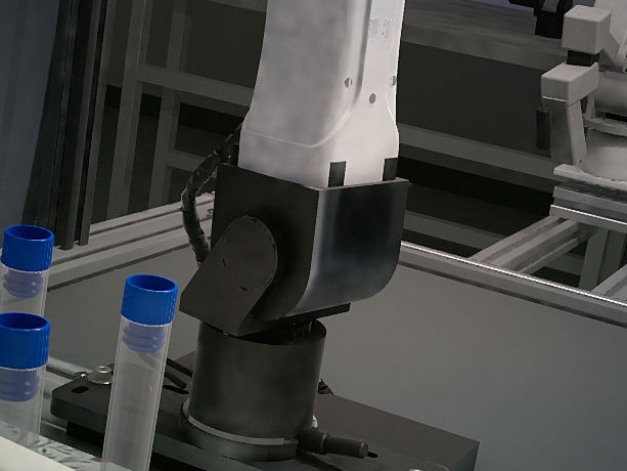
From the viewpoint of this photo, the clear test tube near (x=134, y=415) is 15.8 inches away.
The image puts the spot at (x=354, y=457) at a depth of 25.2 inches.
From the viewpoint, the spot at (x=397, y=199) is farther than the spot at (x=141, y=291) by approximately 9.5 inches.
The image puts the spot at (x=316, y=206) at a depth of 23.1 inches.
